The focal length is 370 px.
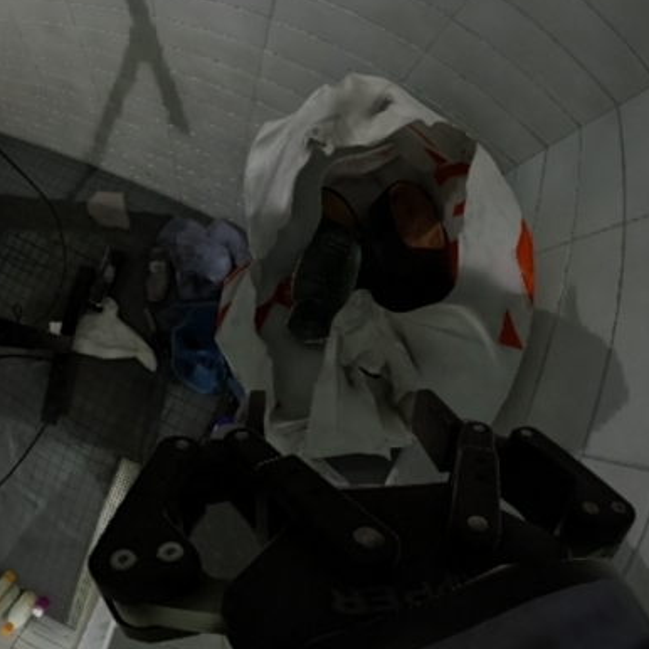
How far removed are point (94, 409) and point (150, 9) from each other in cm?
122.9

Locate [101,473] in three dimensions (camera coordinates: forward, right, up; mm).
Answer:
(1105, -811, -530)

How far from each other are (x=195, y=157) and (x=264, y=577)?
109.4cm

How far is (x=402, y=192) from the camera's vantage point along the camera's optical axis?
0.437 m

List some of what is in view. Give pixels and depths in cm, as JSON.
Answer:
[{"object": "white towel", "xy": [98, 337], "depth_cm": 115.6}]

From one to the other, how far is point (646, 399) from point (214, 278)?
1.265 metres

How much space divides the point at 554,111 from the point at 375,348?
1.504 feet

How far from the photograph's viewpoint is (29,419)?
3.423 feet

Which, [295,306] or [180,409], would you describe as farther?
[180,409]

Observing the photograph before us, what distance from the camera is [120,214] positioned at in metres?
1.222

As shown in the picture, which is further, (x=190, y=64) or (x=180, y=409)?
(x=180, y=409)

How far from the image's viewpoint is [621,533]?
0.067 metres

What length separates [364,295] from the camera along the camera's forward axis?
25.9 cm

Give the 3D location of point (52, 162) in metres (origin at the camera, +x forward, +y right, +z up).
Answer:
(1.166, -1.103, 0.724)

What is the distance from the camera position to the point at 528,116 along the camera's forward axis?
0.438 m

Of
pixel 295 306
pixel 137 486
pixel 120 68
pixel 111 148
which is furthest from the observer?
pixel 111 148

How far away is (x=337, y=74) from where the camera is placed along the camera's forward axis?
527mm

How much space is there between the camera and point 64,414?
1091 millimetres
